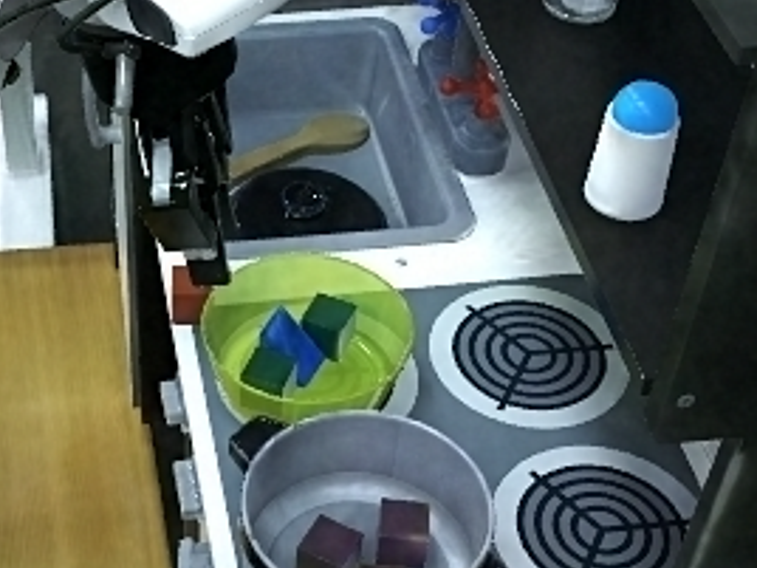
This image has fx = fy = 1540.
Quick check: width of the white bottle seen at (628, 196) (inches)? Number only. 1.2
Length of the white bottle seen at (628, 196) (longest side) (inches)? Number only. 2.4
